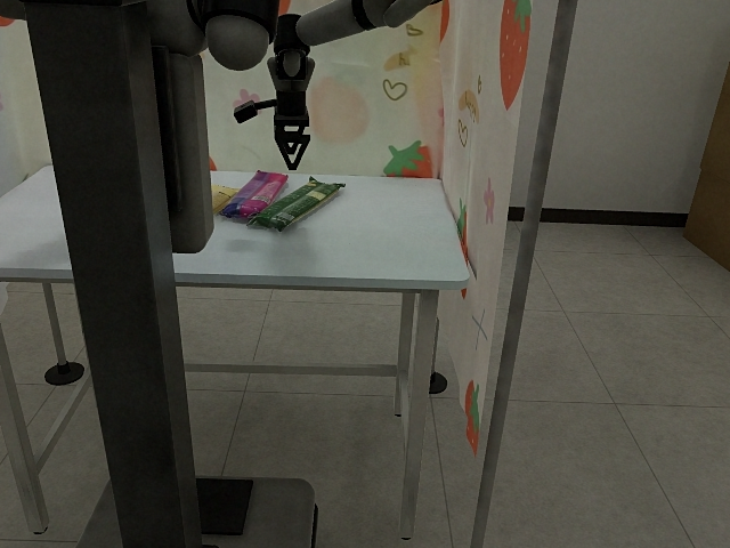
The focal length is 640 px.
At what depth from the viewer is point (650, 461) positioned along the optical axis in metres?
1.85

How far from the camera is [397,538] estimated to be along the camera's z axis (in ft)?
5.14

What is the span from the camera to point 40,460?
1519 millimetres

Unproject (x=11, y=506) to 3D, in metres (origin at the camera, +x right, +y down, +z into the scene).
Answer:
(-0.885, 0.582, 1.607)

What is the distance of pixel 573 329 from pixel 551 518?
1004mm

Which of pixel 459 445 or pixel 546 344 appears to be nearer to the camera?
pixel 459 445

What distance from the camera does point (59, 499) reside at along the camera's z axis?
163.3cm

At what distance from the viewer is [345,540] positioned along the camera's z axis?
155.5 centimetres

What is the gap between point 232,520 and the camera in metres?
1.33

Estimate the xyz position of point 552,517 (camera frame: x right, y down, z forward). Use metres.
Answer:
(0.482, 0.625, 1.645)

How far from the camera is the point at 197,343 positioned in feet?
7.55

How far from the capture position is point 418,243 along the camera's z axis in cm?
133.1

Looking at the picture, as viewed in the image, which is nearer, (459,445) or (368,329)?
(459,445)

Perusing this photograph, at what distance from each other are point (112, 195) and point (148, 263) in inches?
3.73

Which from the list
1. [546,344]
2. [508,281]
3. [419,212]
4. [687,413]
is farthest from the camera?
[508,281]

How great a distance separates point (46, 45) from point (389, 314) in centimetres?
194.5

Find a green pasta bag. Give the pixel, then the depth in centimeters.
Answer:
(278, 218), 136.9 centimeters

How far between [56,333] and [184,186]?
4.481 ft
